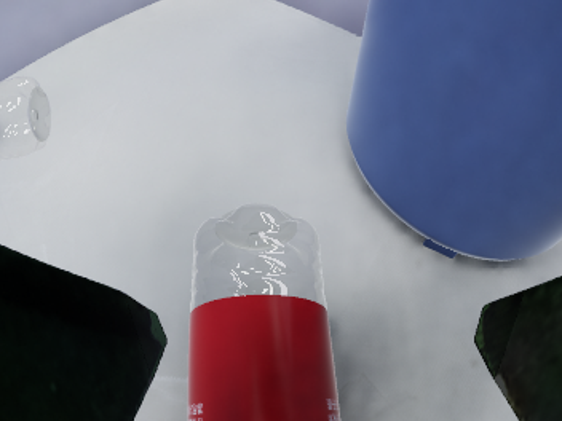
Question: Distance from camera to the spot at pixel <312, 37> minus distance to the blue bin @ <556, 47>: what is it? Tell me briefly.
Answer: 0.281 m more distance.

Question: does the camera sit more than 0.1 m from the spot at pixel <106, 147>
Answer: Yes.

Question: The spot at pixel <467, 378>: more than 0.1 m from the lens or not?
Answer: Yes.

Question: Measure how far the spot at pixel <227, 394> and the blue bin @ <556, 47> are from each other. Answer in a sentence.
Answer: I'd say 0.176 m.

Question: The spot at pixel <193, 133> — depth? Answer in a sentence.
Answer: That's 0.285 m.

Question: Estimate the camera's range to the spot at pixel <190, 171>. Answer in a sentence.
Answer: It's about 0.263 m away.

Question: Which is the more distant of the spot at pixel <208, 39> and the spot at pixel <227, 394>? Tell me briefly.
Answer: The spot at pixel <208, 39>.

